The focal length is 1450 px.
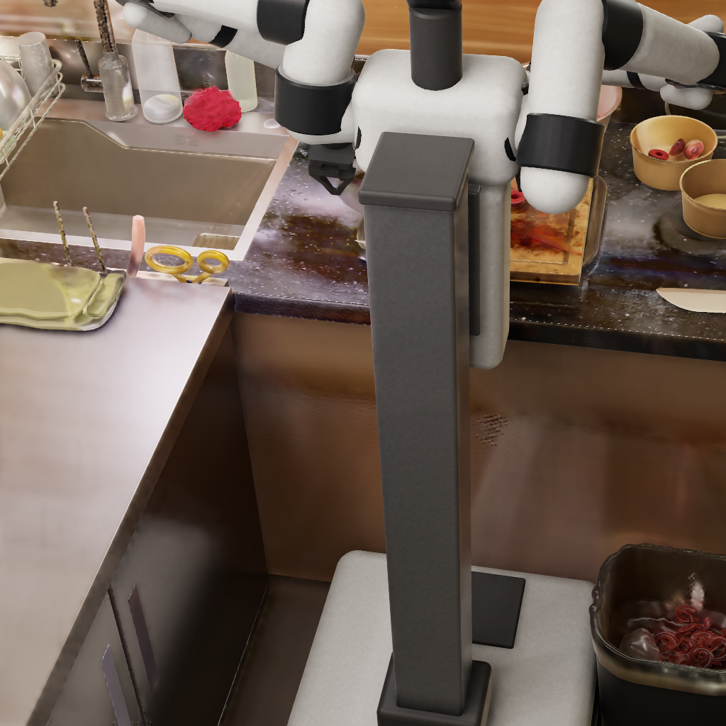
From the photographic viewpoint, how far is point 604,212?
2.337m

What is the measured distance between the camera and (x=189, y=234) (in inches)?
106.34

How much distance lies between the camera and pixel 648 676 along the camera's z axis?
7.294 ft

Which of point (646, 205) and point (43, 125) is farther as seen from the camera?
point (43, 125)

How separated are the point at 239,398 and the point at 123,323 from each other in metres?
0.273

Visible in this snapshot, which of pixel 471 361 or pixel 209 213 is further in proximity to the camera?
pixel 209 213

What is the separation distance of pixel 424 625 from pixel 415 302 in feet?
1.932

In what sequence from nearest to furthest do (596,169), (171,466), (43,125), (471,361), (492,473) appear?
(596,169)
(471,361)
(171,466)
(492,473)
(43,125)

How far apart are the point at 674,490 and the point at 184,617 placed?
2.654 feet

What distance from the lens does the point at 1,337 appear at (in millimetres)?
2143

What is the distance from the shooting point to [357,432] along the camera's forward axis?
95.39 inches

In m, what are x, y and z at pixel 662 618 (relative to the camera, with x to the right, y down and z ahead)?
(0.498, 0.425, 2.418)

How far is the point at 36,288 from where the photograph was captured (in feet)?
7.191

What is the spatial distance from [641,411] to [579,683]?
0.452 meters

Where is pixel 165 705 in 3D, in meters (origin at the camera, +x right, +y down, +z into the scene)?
(-0.290, 0.502, 2.133)

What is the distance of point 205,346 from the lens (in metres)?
2.111

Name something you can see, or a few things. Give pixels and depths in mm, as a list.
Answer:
- red scrubber [214,105]: 2579 mm
- green towel [84,303]: 2161 mm
- large kitchen knife [700,303]: 2146 mm

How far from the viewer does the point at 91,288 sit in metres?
2.187
